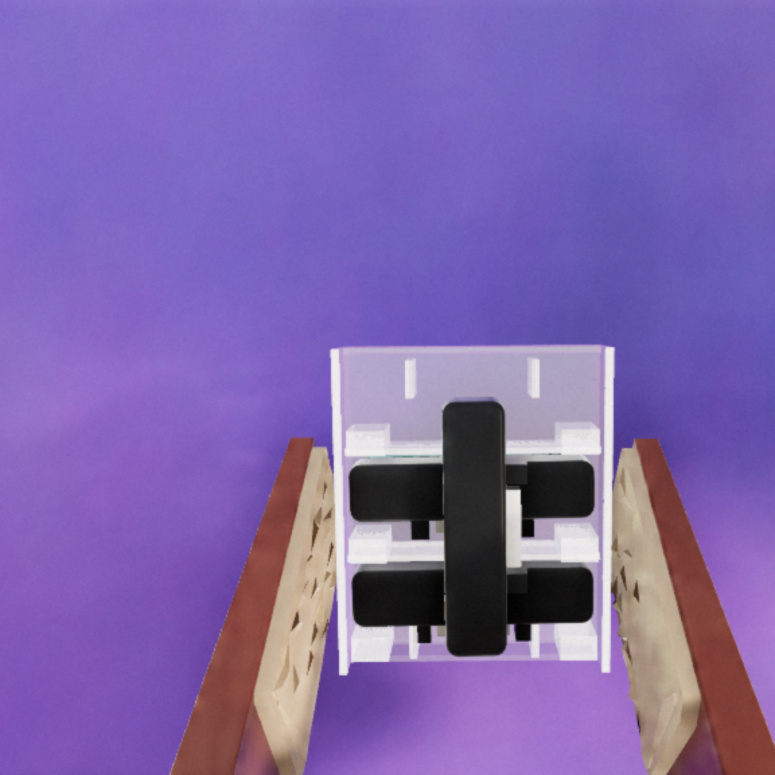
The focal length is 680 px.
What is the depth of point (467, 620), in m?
0.104
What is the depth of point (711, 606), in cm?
8.2
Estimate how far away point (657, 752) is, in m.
0.085
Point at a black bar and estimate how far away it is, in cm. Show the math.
Pixel: (468, 510)
Edge pixels: (483, 397), (487, 656)
Span in the image = sqrt((487 - 483)**2 + (656 - 397)**2) = 259 px
True span ~ 4.0 cm
Depth = focal length * true span / span in the image = 680 * 4.0 / 259 = 10.5 cm
